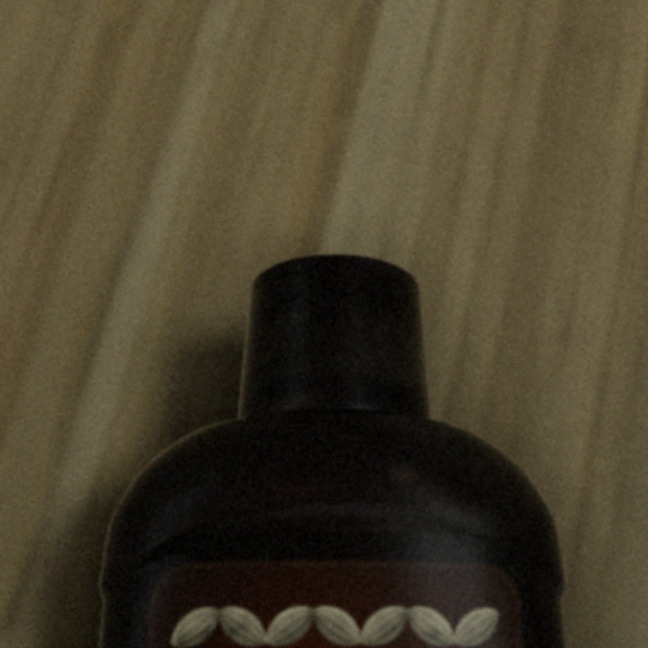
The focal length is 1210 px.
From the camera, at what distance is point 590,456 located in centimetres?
21.5

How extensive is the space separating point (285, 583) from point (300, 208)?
0.086 meters

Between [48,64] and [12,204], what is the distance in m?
0.032

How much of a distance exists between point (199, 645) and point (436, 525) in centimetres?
3.8

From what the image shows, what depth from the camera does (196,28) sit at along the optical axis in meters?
0.248

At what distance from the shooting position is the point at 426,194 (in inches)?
9.20

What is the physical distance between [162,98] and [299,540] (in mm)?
107

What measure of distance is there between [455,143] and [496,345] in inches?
1.68

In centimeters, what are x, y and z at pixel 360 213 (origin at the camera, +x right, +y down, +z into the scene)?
(0.7, -2.1, 23.3)

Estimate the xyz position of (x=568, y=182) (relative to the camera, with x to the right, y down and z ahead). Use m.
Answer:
(0.048, -0.028, 0.234)

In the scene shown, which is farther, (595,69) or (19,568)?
(595,69)

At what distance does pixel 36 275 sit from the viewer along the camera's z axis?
0.231 meters

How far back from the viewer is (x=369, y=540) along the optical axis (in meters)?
0.173

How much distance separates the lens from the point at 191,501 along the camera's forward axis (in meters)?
0.176

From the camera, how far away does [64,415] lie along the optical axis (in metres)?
0.221

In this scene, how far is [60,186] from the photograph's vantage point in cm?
23.7

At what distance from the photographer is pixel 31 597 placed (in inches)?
8.27

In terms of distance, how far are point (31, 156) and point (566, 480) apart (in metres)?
0.120

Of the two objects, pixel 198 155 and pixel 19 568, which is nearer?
pixel 19 568

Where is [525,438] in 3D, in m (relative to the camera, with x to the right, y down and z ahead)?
(0.036, 0.021, 0.217)
